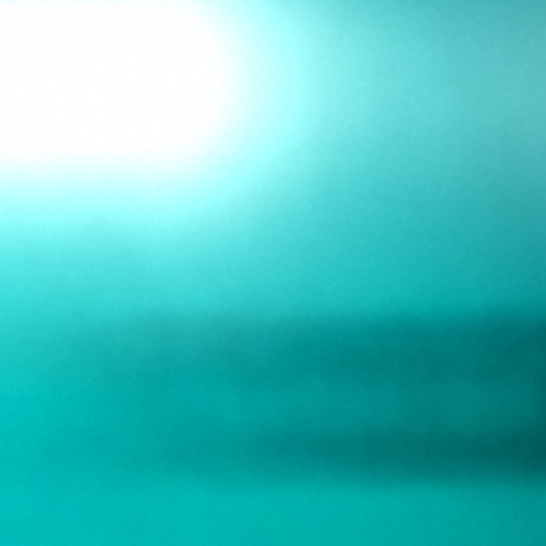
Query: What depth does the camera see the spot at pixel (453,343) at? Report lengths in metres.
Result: 0.327 m
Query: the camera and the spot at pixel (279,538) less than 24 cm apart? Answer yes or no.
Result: no
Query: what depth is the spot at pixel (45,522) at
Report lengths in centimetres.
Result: 32.9 cm
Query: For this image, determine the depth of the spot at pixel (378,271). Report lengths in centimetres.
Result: 32.3 cm
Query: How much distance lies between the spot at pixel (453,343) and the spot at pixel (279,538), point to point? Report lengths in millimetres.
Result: 68 mm
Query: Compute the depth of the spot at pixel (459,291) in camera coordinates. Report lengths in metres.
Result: 0.325 m
